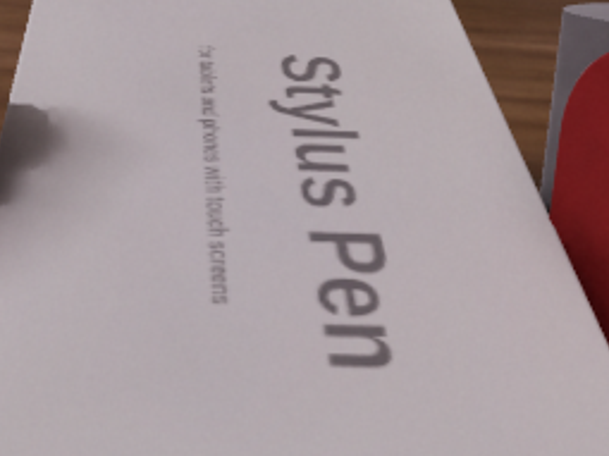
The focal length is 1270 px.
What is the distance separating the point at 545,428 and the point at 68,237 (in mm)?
48

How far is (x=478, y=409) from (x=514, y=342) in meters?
0.01

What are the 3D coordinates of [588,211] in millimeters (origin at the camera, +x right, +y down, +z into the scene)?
(28, -2, 126)

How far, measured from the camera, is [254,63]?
0.16 m

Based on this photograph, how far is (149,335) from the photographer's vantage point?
0.356ft

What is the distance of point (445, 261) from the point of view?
12.3cm

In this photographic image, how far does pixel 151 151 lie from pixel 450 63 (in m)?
0.04

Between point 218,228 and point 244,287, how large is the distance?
0.034 feet

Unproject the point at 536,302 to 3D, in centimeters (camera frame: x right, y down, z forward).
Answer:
(2.1, 0.7, 11.8)

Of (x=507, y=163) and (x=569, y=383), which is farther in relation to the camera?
(x=507, y=163)

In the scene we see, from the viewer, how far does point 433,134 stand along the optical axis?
14.5cm

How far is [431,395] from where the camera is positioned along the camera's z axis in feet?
0.34

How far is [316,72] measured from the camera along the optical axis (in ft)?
0.51

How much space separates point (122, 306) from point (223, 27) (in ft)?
0.21

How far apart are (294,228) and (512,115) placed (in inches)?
6.57

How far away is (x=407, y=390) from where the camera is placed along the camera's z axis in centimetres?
10.6

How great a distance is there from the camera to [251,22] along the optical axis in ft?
0.55

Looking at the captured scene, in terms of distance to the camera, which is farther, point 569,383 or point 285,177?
point 285,177

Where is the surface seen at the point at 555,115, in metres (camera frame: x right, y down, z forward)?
(0.026, -0.012, 0.134)

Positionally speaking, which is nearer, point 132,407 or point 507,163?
point 132,407

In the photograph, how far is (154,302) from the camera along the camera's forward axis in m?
0.11
